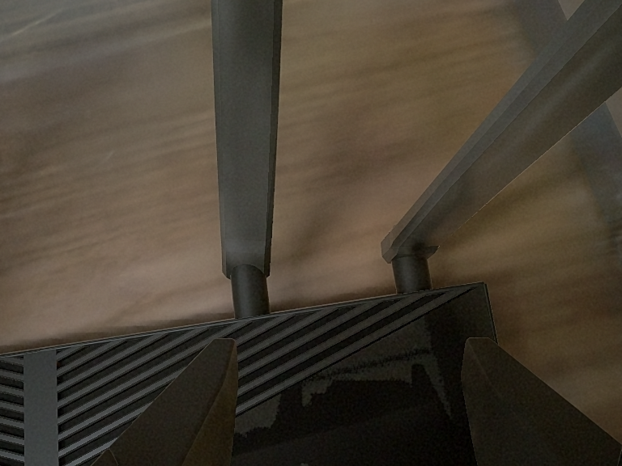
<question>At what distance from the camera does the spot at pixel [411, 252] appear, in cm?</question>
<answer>Around 18.0 cm.</answer>
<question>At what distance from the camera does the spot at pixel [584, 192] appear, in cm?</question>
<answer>Around 21.3 cm.</answer>
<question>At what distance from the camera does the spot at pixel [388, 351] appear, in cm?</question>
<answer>Around 17.1 cm.</answer>
